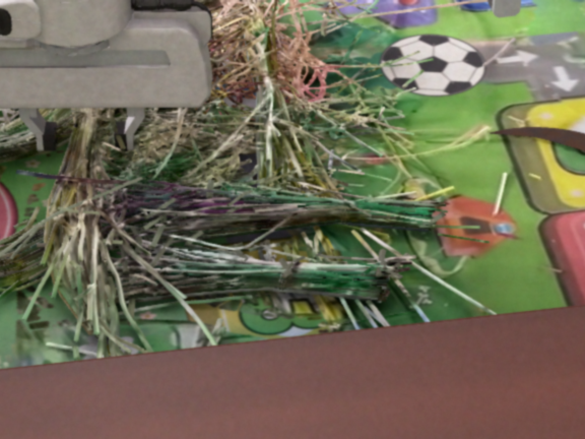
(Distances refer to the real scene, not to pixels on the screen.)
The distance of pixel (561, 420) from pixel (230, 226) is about ninety-two centimetres.
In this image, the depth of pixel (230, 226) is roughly two hundred thirty centimetres.
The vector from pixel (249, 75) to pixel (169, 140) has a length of fourteen centimetres.
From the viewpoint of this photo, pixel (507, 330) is one hundred forty-five centimetres away.
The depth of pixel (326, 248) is two hundred twenty-nine centimetres.
